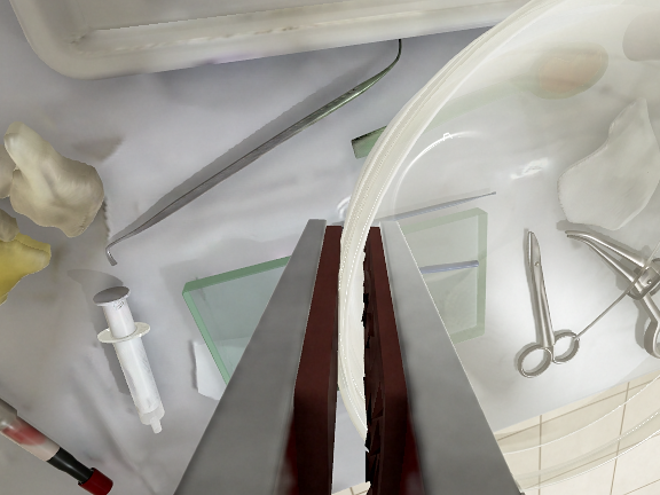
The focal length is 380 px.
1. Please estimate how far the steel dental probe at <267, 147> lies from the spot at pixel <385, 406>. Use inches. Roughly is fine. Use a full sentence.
The spot at pixel <385, 406> lies at a distance from the steel dental probe at <267, 147> of about 6in.
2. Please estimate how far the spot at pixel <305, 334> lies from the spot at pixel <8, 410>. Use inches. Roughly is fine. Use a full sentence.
The spot at pixel <8, 410> lies at a distance from the spot at pixel <305, 334> of about 9in.
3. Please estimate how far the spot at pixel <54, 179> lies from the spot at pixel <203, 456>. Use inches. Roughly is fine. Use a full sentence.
The spot at pixel <203, 456> lies at a distance from the spot at pixel <54, 179> of about 6in.
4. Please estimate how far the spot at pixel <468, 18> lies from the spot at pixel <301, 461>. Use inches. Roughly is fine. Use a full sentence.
The spot at pixel <301, 461> lies at a distance from the spot at pixel <468, 18> of about 7in.
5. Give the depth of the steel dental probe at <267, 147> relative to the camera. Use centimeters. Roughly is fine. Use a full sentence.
The steel dental probe at <267, 147> sits 16cm from the camera.
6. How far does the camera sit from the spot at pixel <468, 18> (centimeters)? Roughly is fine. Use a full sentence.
The depth of the spot at pixel <468, 18> is 15cm.
